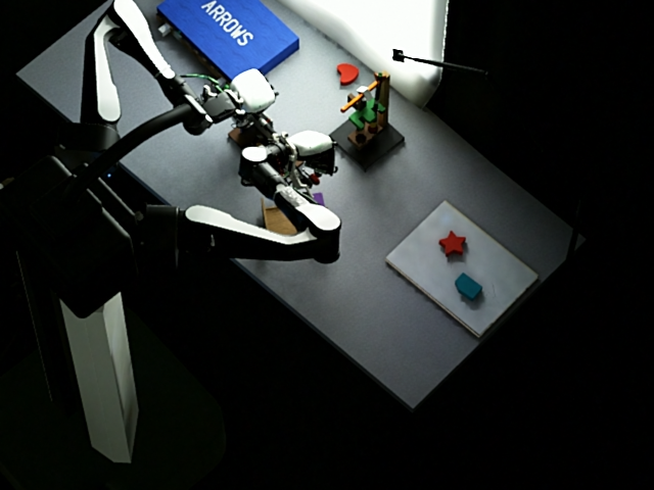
Q1. Compute the depth of the teal block @ (463,287) in camera coordinates. Round it.
A1. 442 cm.

Q2. Compute the depth of the wooden rack @ (361,118) in camera coordinates. Round it.
A2. 450 cm.

Q3. Compute the depth of the red star block @ (452,246) in camera coordinates. Round it.
A3. 446 cm.

Q4. Compute the depth of the spot at pixel (488,280) in camera coordinates. Round it.
A4. 444 cm.

Q5. Compute the depth of the spot at pixel (222,67) in camera coordinates. Round it.
A5. 466 cm.

Q6. Compute the depth of the spot at pixel (478,345) in camera coordinates. Round it.
A6. 439 cm.

